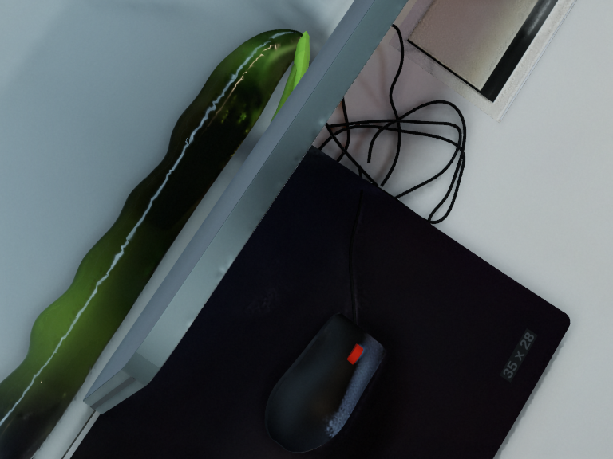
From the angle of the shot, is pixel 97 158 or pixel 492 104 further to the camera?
pixel 492 104

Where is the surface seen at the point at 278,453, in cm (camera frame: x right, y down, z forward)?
(-2.3, 17.9, 126.6)

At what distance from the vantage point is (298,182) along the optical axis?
4.291ft

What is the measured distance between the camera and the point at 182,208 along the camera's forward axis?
1.296 meters

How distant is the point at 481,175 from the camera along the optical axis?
1.373 m

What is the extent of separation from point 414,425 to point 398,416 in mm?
15

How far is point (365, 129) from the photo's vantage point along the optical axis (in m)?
1.355

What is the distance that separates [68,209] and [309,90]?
1.059ft

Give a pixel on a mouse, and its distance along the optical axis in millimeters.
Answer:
[291, 421], 1251 millimeters

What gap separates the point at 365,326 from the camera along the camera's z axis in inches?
51.17

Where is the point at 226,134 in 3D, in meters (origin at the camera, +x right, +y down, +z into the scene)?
(-0.066, -0.079, 1.316)

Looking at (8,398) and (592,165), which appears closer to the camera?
(8,398)

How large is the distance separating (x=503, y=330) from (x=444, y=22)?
0.275 meters

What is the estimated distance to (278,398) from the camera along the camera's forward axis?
49.32 inches

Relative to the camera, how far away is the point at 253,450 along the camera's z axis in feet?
4.138

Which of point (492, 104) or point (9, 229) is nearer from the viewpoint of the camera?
point (9, 229)

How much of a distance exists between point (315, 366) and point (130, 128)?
24.9 cm

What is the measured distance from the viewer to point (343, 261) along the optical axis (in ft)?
4.277
